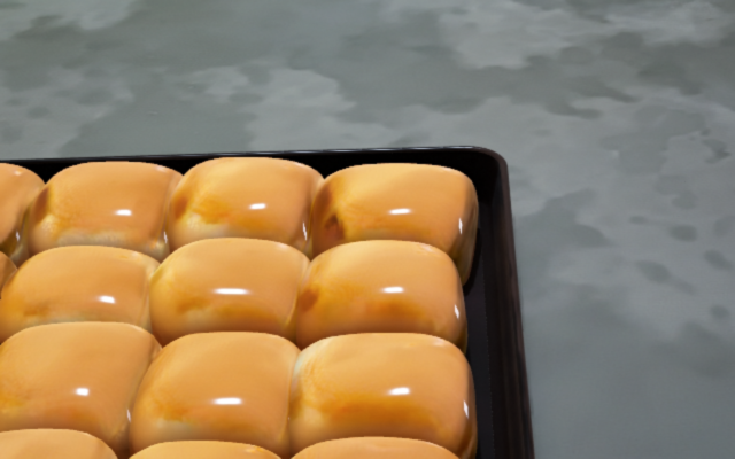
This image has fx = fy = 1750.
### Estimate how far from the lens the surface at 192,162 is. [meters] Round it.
1.08

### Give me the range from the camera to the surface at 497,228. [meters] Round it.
1.02

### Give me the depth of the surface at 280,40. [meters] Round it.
1.30

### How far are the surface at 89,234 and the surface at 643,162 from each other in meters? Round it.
0.36

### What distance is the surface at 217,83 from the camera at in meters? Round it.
1.25

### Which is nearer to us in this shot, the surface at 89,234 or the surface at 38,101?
surface at 89,234

